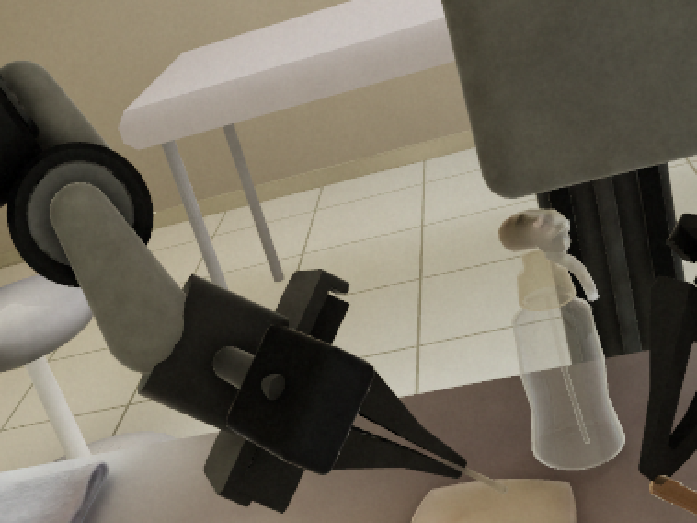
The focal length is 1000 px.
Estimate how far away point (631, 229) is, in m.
0.817
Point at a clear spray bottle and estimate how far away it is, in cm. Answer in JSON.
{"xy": [558, 326], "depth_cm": 50.8}
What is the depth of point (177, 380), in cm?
40.9
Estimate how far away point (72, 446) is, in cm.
232.0
